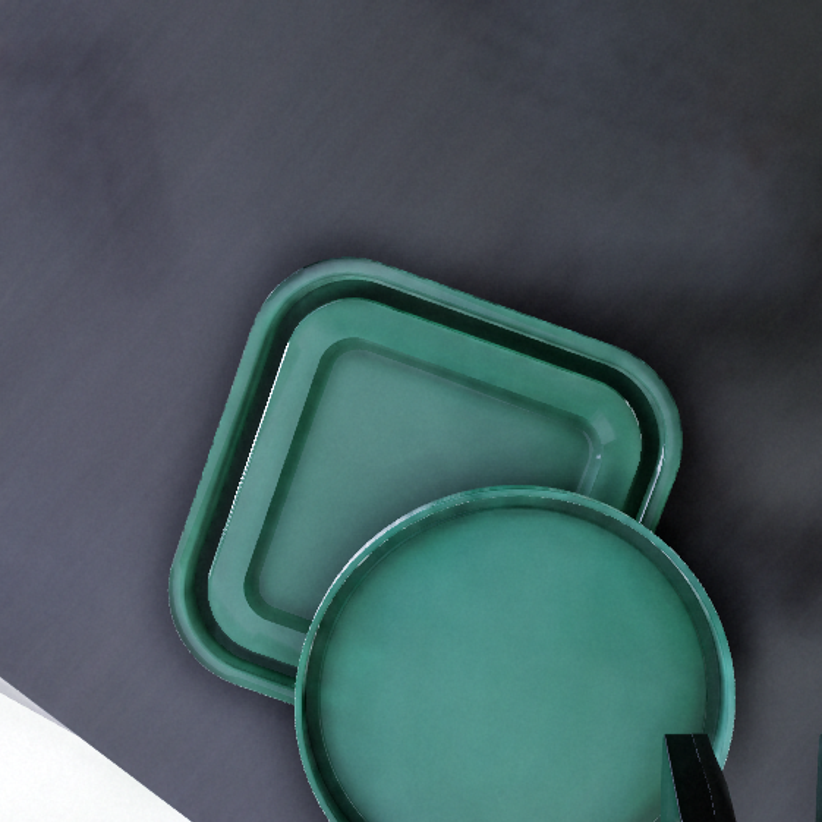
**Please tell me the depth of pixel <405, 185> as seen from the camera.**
20.1cm

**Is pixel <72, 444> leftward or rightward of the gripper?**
Left

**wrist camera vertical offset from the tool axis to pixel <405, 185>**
Up by 10.4cm

